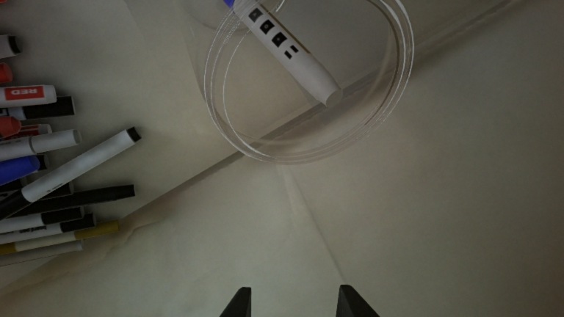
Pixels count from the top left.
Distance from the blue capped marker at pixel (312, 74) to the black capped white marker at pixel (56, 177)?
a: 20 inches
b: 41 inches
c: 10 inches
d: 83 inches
c: 10 inches
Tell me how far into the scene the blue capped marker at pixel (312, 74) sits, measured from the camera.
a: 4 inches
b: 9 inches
b: 9 inches
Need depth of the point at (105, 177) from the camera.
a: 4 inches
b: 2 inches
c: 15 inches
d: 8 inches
c: 15 inches
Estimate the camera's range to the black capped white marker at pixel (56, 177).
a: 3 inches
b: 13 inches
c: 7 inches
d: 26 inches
b: 13 inches
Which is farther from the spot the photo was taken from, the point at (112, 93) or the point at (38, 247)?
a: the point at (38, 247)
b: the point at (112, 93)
a: the point at (38, 247)
